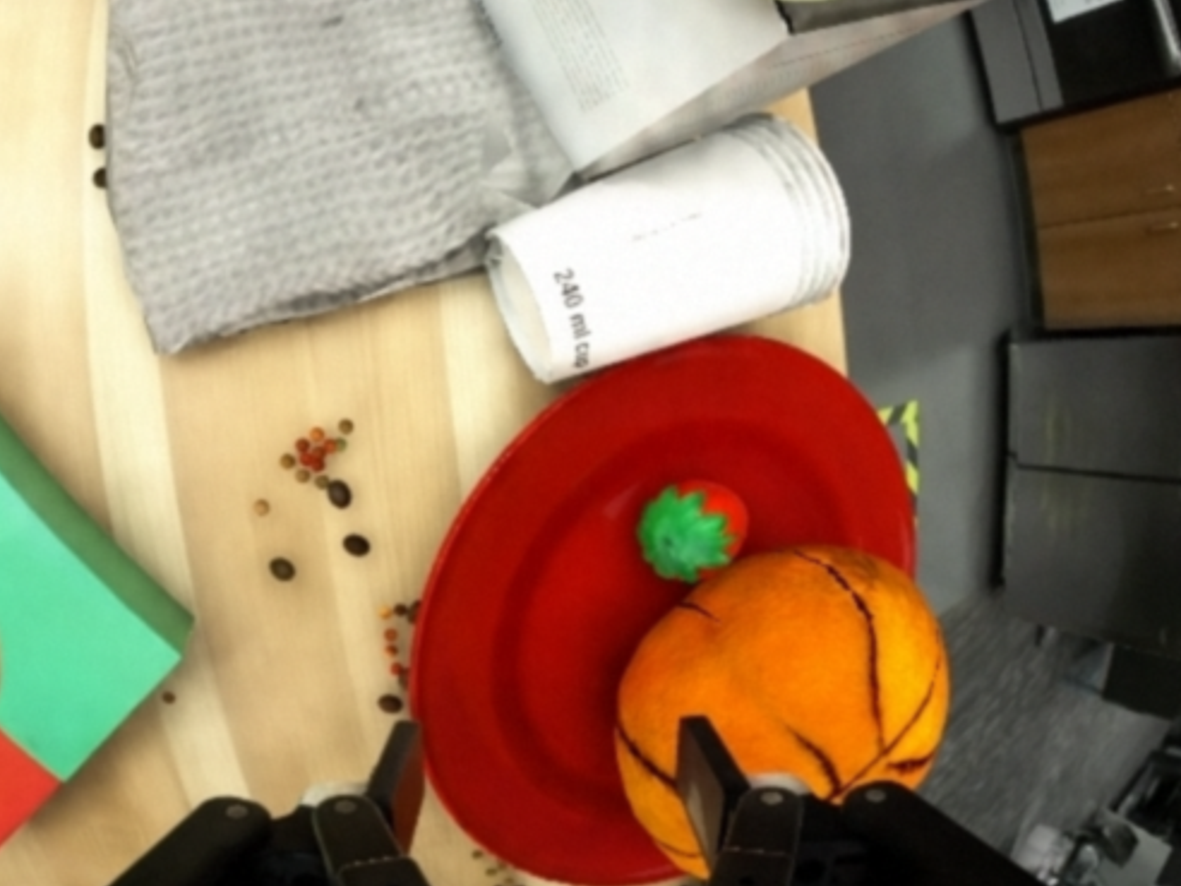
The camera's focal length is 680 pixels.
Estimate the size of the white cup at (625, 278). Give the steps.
Actual size ≈ 13.2 cm
Edges: (508, 331), (837, 184)
Size in the image = √((837 - 508)² + (331 - 184)²) = 360 px
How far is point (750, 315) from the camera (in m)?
0.233
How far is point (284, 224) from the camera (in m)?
0.214
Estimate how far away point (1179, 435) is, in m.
1.151
